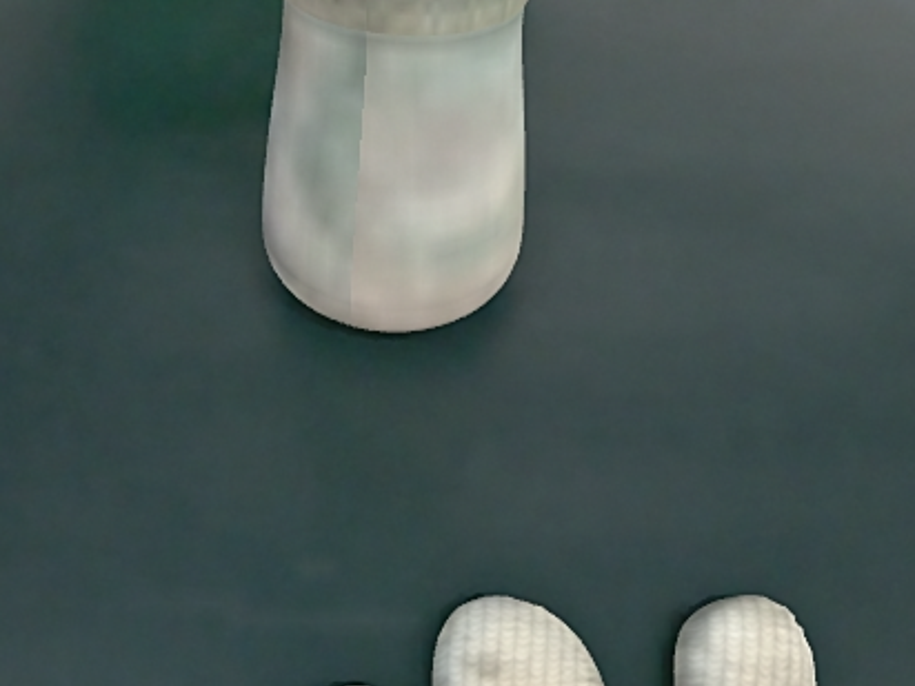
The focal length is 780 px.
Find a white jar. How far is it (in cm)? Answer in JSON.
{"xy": [445, 176], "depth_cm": 15.0}
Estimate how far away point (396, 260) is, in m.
0.163
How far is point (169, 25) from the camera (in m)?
0.288
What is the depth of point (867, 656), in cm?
13.6
